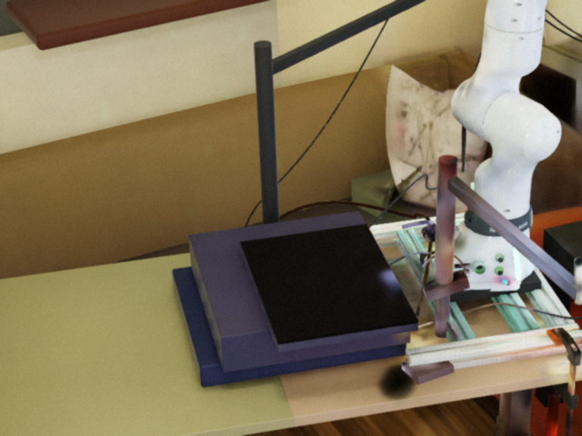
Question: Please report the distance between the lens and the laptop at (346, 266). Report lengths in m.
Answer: 2.83 m

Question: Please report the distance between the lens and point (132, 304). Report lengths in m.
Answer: 3.02 m

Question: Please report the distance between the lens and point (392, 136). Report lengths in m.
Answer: 4.17 m

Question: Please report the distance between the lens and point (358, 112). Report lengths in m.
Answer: 4.30 m

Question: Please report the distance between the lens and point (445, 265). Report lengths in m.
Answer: 2.79 m

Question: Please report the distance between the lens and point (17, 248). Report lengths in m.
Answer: 3.96 m

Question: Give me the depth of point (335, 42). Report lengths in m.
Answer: 3.10 m

